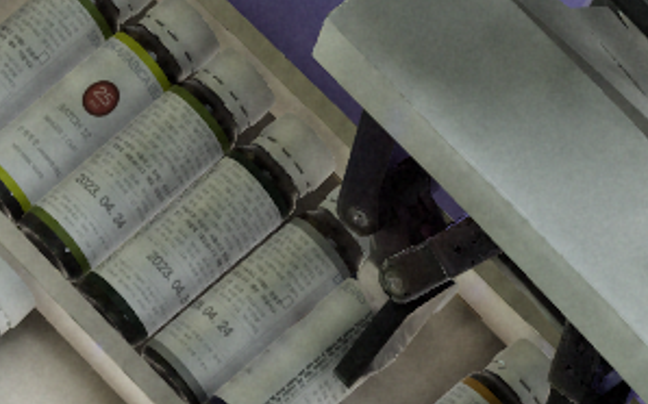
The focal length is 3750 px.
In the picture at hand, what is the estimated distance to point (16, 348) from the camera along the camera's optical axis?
1041 mm

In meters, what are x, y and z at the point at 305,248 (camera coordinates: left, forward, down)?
(0.005, 1.021, 0.013)

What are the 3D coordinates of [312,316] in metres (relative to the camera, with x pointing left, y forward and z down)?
(0.003, 1.017, 0.031)

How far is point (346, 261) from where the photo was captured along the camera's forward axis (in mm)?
1024

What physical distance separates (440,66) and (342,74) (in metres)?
0.024

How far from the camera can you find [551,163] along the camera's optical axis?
812 millimetres

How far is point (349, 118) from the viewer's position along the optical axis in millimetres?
1065

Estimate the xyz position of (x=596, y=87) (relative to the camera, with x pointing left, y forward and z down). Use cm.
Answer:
(-5.9, 82.1, -2.5)

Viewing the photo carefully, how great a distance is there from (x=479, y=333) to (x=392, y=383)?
0.028m

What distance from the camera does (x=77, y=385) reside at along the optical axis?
3.398ft

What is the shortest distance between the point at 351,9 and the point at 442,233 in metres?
0.134

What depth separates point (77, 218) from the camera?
1.028m

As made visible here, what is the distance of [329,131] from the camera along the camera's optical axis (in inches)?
40.73

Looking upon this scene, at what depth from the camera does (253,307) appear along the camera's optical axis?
1.016m

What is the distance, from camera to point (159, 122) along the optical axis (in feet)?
3.408
